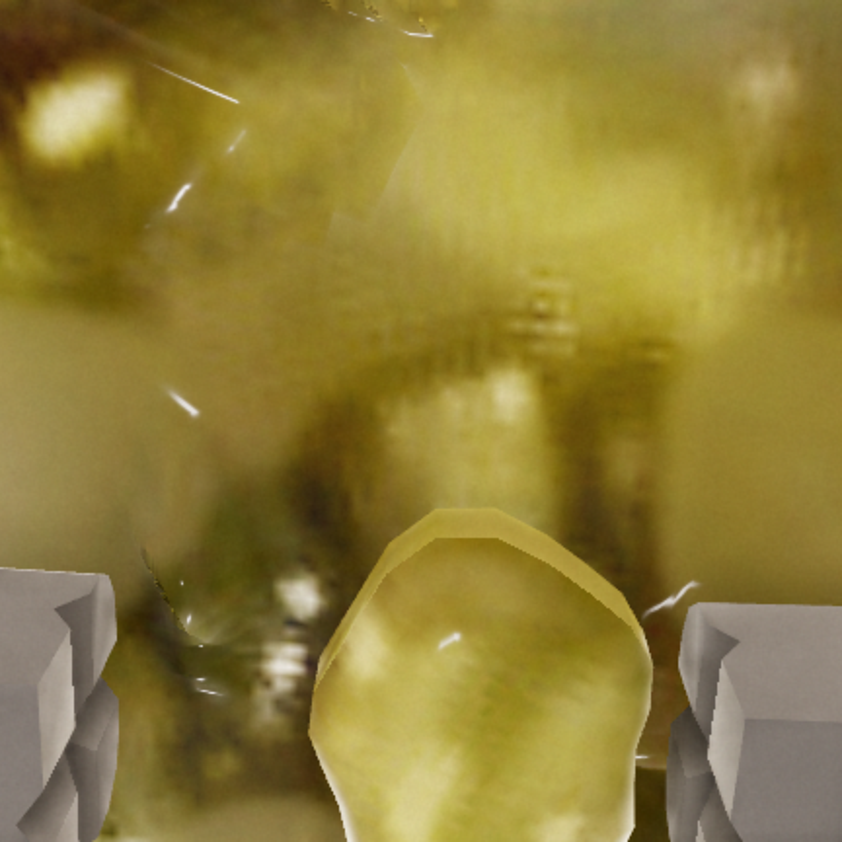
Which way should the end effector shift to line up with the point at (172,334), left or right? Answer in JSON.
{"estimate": "left"}
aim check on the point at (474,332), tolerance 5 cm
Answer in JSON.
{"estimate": true}
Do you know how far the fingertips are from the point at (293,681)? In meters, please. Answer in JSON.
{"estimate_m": 0.010}
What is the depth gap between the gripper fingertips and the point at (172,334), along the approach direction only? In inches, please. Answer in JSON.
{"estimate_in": 0.2}
